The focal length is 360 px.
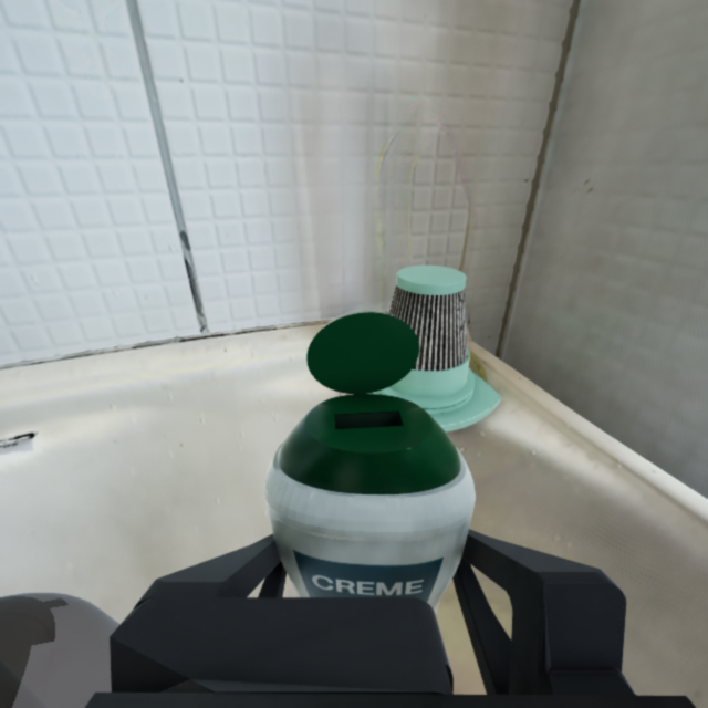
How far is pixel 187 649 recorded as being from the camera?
0.244 feet

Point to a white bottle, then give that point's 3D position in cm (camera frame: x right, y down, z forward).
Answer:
(399,498), at (1.4, 4.4, 11.0)

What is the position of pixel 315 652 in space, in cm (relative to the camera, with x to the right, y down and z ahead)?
(-0.8, 6.0, 7.3)

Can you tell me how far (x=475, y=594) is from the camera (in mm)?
135

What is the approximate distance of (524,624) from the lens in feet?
0.30

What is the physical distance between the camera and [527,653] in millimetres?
92

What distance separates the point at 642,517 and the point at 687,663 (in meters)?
0.07

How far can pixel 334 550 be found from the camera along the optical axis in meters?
0.12

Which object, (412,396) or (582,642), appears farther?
(412,396)

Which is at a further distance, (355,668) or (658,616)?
(658,616)

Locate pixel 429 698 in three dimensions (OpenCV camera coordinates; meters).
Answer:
(0.013, 0.059, 0.061)

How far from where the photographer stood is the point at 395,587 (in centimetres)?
13.3

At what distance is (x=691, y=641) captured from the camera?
17.5 cm

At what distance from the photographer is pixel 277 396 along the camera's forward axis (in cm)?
31.3

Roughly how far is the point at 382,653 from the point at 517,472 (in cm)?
21.0

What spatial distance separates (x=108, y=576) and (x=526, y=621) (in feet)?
1.03

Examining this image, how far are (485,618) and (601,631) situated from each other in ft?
0.17

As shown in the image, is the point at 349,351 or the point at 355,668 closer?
the point at 355,668
